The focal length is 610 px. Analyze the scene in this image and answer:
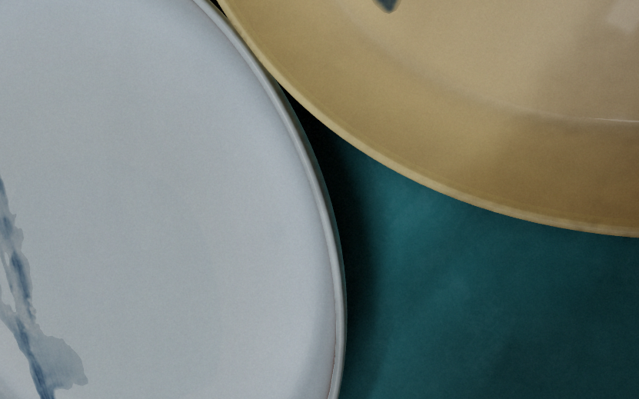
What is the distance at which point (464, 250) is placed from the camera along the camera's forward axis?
0.142 m

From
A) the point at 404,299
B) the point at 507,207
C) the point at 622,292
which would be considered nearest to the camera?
the point at 507,207

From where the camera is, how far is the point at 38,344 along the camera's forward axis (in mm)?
205

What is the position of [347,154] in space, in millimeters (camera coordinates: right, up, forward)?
(7, 11, 147)

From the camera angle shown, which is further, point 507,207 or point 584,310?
point 584,310

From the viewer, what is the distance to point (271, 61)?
0.411 feet

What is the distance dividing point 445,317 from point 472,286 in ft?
0.036

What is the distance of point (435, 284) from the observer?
147mm

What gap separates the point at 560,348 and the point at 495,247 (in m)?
0.027

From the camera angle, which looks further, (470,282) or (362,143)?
(470,282)

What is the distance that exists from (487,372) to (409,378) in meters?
0.020

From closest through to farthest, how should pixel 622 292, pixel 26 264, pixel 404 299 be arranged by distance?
pixel 622 292, pixel 404 299, pixel 26 264

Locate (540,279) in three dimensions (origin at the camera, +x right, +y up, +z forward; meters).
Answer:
(0.049, -0.018, 0.137)

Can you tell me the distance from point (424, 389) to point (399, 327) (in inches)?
0.68

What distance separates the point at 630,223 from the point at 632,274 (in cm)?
3.6

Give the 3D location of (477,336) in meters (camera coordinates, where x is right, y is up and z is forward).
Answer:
(0.037, -0.032, 0.146)

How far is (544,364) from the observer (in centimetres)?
14.1

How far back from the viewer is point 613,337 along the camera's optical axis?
13.4cm

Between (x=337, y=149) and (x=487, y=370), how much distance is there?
6.3 centimetres

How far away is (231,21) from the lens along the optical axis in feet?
0.417

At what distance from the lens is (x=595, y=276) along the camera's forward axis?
132 millimetres

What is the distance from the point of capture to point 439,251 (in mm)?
144

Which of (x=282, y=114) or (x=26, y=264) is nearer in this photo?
(x=282, y=114)
